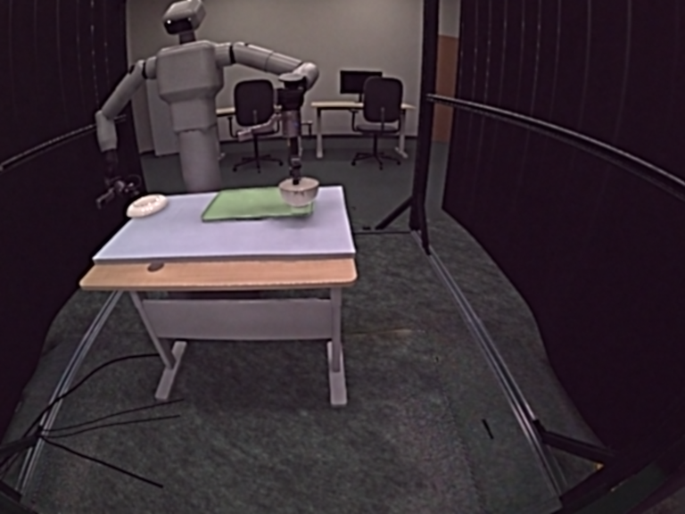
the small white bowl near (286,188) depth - 0.92 meters
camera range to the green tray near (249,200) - 1.09 meters
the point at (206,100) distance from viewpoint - 1.08 meters
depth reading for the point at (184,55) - 0.94 meters
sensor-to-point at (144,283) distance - 0.70 meters
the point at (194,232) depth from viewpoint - 0.89 meters
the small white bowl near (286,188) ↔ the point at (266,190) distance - 0.29 meters
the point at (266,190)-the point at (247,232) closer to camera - the point at (247,232)
